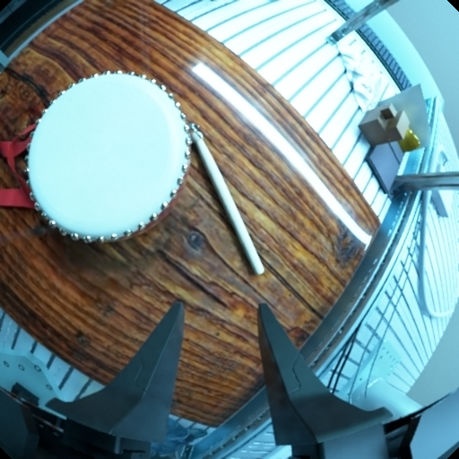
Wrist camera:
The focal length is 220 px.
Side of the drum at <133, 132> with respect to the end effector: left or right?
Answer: left
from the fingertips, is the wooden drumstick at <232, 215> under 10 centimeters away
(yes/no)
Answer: no
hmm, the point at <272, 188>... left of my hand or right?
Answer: right
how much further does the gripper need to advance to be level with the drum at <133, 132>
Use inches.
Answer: about 4.3 inches
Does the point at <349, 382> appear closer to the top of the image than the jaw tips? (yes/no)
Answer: no
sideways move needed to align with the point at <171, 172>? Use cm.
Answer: left by 4.3 centimeters
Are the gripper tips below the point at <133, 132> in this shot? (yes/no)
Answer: yes
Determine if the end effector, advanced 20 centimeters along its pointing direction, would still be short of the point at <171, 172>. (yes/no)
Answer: no
